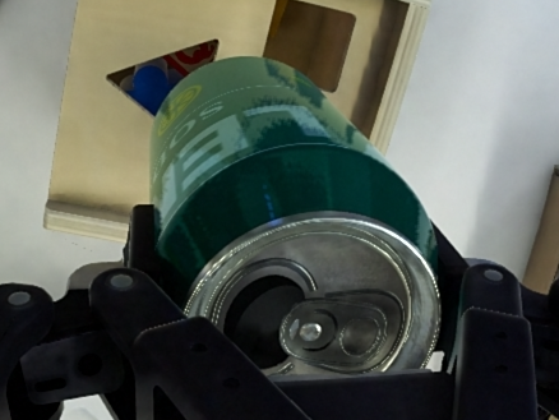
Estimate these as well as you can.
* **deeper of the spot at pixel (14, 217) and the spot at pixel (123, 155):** The spot at pixel (14, 217)
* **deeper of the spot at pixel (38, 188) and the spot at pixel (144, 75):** The spot at pixel (38, 188)
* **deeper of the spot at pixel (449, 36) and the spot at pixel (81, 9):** The spot at pixel (449, 36)
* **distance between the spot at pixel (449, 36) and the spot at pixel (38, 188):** 0.287 m
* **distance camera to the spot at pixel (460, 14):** 0.407 m
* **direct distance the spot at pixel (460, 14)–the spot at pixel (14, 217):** 0.324 m
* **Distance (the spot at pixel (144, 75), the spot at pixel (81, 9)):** 0.092 m
